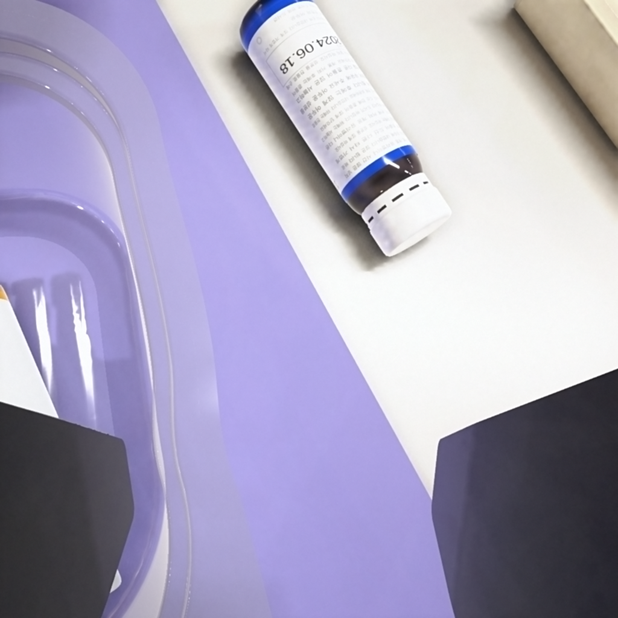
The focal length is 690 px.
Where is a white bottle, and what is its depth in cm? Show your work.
Location: (312, 85)
Opposite edges: (291, 119), (362, 72)
Apparent size = √((362 − 291)² + (119 − 72)²) = 85 px
Physical size ≈ 2.3 cm
Depth = focal length × physical size ÷ apparent size = 690 × 2.3 ÷ 85 = 18.7 cm
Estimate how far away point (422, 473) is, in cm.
18.8
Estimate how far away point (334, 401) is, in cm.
18.6
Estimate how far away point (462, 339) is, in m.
0.20
